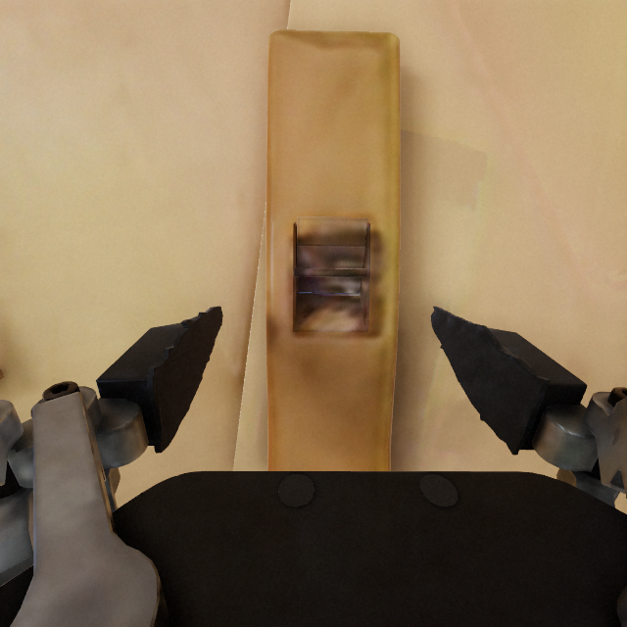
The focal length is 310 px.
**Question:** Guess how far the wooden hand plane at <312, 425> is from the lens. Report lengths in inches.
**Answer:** 5.3 in

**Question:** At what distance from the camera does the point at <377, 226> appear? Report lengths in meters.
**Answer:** 0.128 m

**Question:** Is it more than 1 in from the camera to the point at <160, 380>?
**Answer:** yep

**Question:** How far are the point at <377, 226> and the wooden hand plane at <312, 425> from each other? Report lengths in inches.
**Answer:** 3.5 in

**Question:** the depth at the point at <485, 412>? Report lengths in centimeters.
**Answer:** 8.7 cm

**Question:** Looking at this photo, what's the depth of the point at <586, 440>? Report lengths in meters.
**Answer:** 0.063 m

